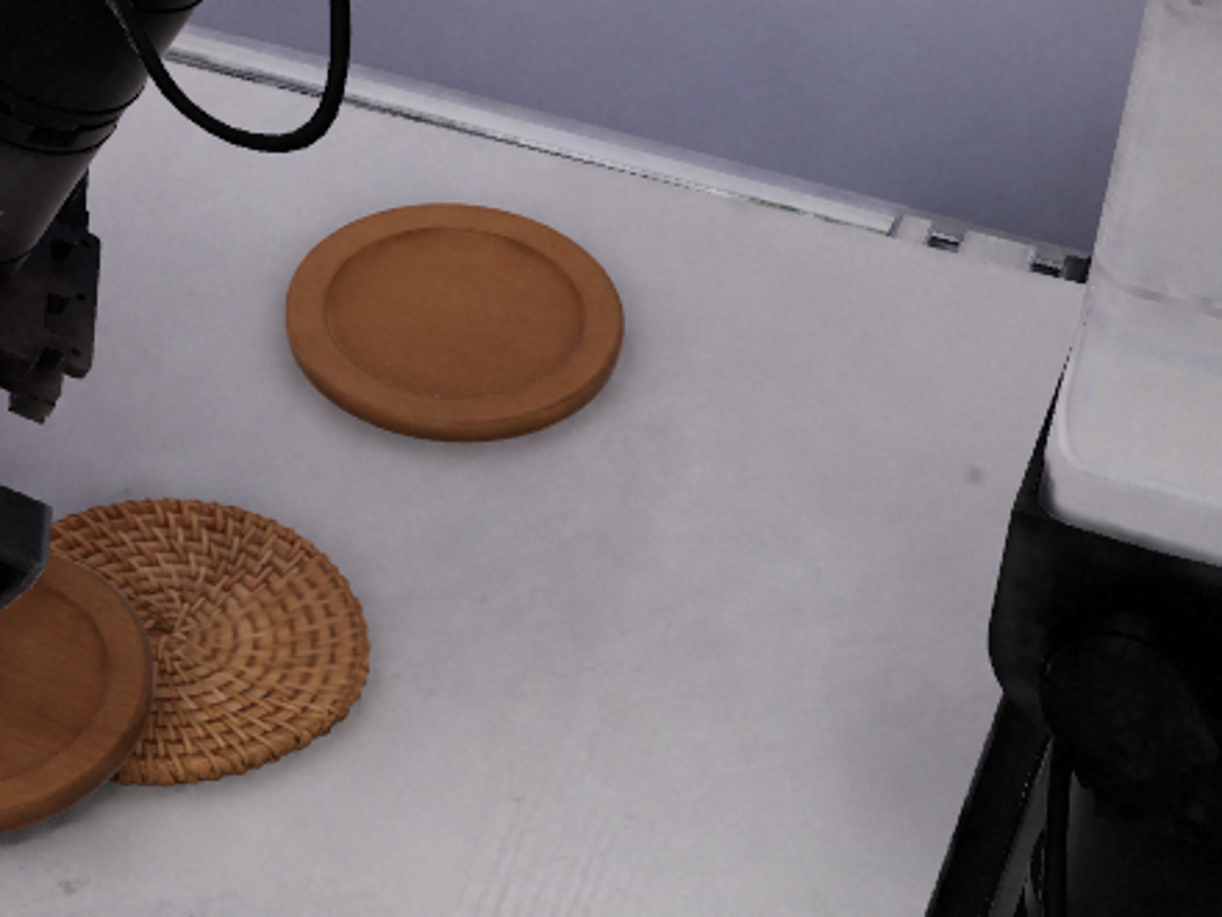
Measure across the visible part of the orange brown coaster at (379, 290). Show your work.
Actual span ≈ 9.2 cm
Edges: (283, 322), (624, 322)
Span in pixels = 624 - 283 = 341 px
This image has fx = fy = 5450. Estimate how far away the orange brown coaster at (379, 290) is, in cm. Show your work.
Depth = focal length * actual span / span in pixels = 5450 * 9.2 / 341 = 147.0 cm
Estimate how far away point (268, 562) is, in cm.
138.7
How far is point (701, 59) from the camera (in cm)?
158.4
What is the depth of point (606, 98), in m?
1.604
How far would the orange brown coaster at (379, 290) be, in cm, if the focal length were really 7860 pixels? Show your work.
Depth = focal length * actual span / span in pixels = 7860 * 9.2 / 341 = 212.1 cm
